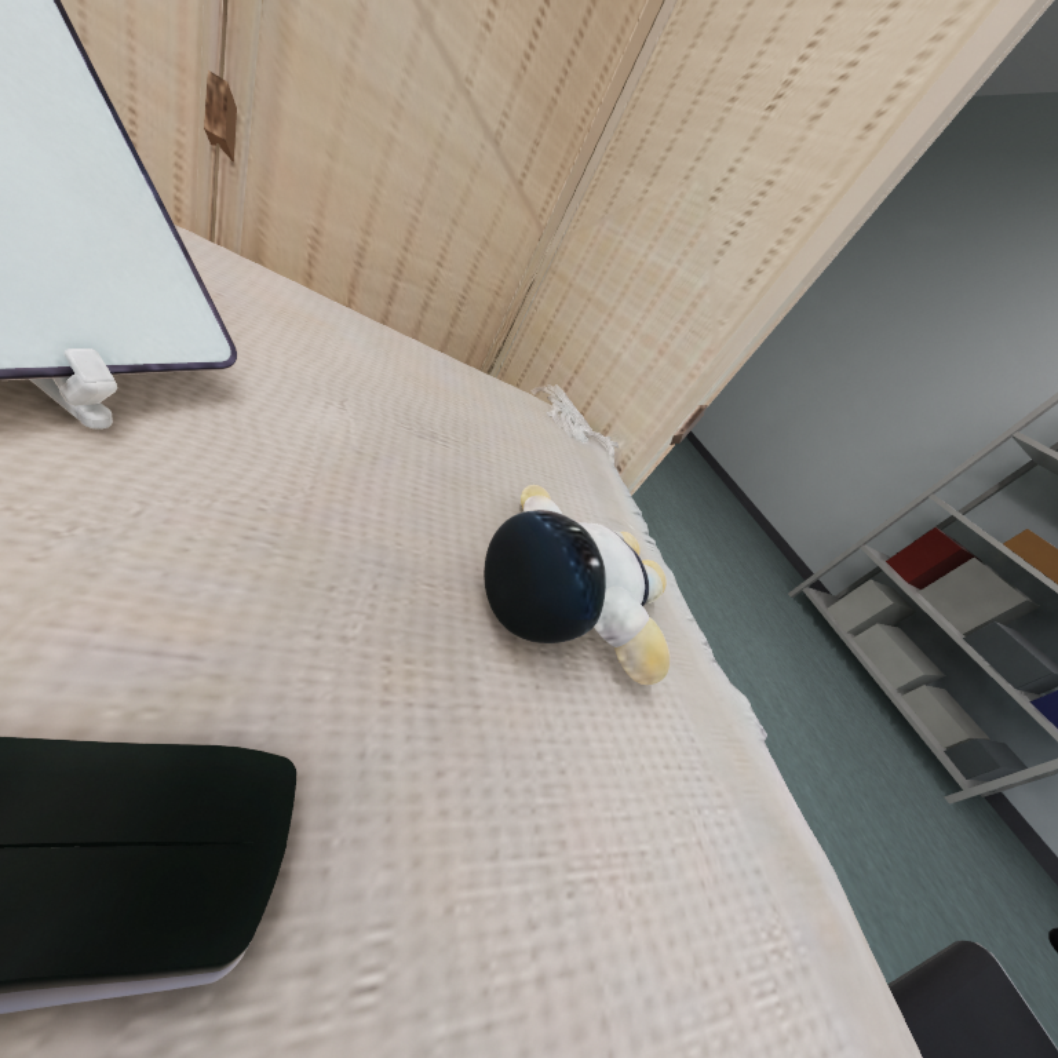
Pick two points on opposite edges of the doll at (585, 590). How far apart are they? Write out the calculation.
True size ≈ 12.7 cm
Edge pixels: (490, 541), (661, 630)
Size in the image = √((661 - 490)² + (630 - 541)²) = 193 px
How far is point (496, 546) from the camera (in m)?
0.261
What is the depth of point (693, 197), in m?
0.543
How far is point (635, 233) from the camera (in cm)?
61.5
